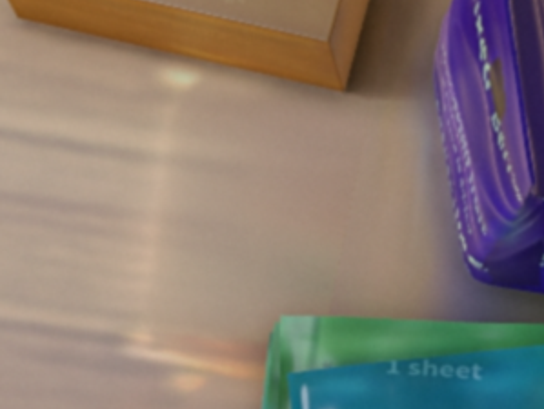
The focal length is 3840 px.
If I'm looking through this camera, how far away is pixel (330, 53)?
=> about 1.60 metres
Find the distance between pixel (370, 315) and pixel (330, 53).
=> about 0.12 metres
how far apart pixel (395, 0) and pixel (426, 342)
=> about 0.16 metres
